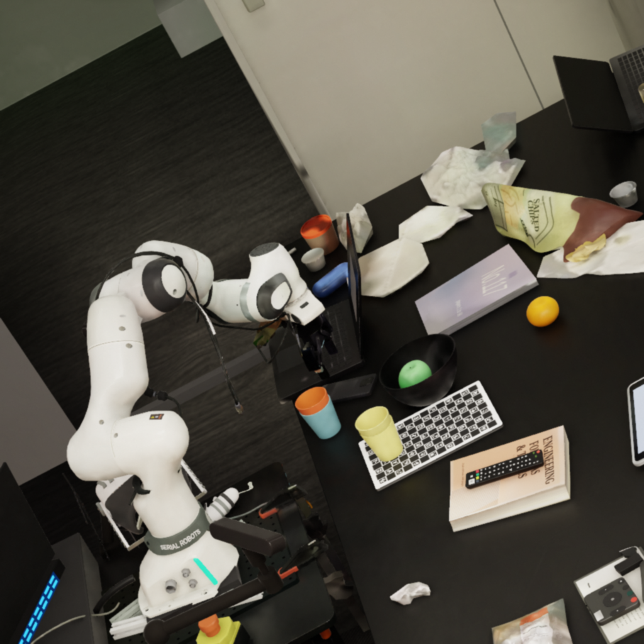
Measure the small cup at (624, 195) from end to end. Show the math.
Physical span ≈ 6.2 cm
Edge pixels: (617, 202), (636, 184)
Apparent span = √((636 - 617)² + (202 - 184)²) = 26 px
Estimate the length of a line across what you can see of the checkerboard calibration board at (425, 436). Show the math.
Physical span ≈ 30.1 cm
Edge pixels: (367, 467), (491, 403)
Apparent span = √((491 - 367)² + (467 - 403)²) = 140 px
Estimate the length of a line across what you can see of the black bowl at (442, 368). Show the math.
Physical span ≈ 17.4 cm
Edge pixels: (386, 390), (457, 354)
Apparent span = √((457 - 386)² + (390 - 354)²) = 80 px
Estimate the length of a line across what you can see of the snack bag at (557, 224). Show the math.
Physical span ≈ 14.0 cm
Edge pixels: (553, 250), (563, 193)
Apparent span = √((563 - 553)² + (250 - 193)²) = 58 px
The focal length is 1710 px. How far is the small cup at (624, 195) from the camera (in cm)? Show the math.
Depth = focal length × physical span / apparent span = 1710 × 6.2 / 26 = 407.8 cm
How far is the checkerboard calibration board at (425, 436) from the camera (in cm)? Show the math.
Depth = focal length × physical span / apparent span = 1710 × 30.1 / 140 = 367.6 cm
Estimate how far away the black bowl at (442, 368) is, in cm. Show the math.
Depth = focal length × physical span / apparent span = 1710 × 17.4 / 80 = 371.9 cm
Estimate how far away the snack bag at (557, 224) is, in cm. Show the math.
Depth = focal length × physical span / apparent span = 1710 × 14.0 / 58 = 412.8 cm
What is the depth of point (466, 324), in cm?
399.1
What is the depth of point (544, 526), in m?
3.273
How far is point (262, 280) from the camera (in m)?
3.722
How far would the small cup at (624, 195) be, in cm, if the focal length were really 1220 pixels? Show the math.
Depth = focal length × physical span / apparent span = 1220 × 6.2 / 26 = 290.9 cm
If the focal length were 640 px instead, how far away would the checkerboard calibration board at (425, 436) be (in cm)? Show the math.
Depth = focal length × physical span / apparent span = 640 × 30.1 / 140 = 137.6 cm
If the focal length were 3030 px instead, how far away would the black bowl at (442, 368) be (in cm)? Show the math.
Depth = focal length × physical span / apparent span = 3030 × 17.4 / 80 = 659.0 cm
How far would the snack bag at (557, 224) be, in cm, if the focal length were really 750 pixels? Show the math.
Depth = focal length × physical span / apparent span = 750 × 14.0 / 58 = 181.0 cm
